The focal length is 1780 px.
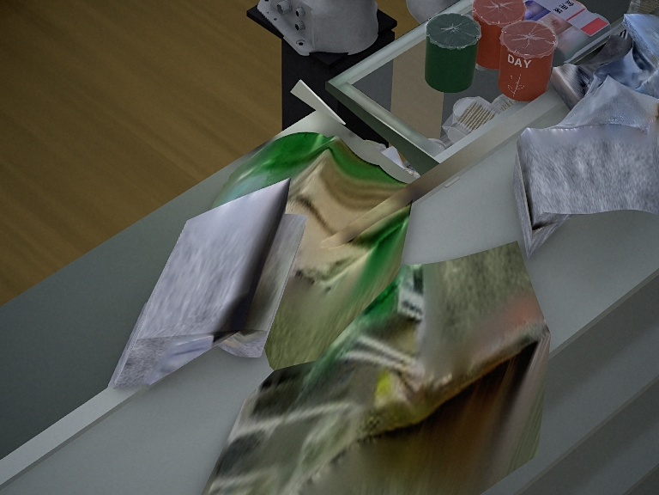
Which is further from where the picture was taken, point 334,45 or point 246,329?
point 334,45

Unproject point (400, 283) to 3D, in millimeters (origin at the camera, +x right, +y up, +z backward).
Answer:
(92, -46, -2322)

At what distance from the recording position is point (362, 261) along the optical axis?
2.324 metres

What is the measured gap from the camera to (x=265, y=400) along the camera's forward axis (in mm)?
2182

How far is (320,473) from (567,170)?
1.789 feet

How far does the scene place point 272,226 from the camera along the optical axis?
88.34 inches

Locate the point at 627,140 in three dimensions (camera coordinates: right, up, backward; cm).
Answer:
(38.7, 13.9, -231.5)

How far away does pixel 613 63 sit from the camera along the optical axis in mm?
2522

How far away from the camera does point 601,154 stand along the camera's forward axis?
2310 mm

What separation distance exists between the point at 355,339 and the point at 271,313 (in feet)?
0.383

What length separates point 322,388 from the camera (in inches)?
85.76

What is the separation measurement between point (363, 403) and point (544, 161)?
42.4 cm

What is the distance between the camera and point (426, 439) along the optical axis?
209.2 cm

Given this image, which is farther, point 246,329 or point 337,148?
point 337,148

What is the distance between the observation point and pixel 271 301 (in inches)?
87.20

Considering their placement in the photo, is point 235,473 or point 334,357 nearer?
point 235,473

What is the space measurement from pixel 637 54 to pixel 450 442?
708 mm
